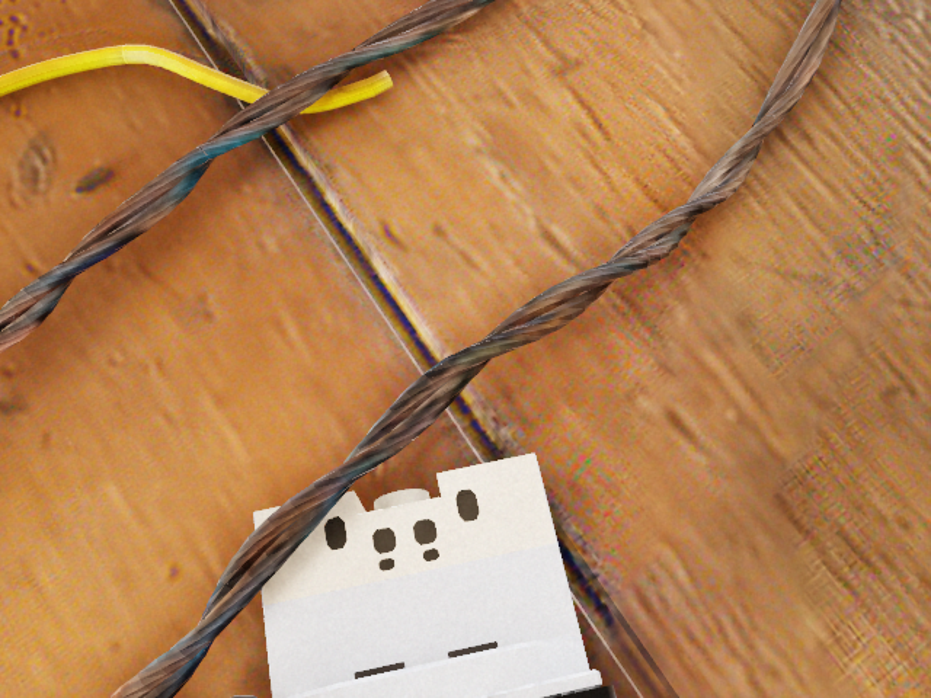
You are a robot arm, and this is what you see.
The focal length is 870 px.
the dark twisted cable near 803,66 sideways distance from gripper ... right 4.9 centimetres
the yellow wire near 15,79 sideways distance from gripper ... left 7.9 centimetres
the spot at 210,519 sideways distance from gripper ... left 4.1 centimetres
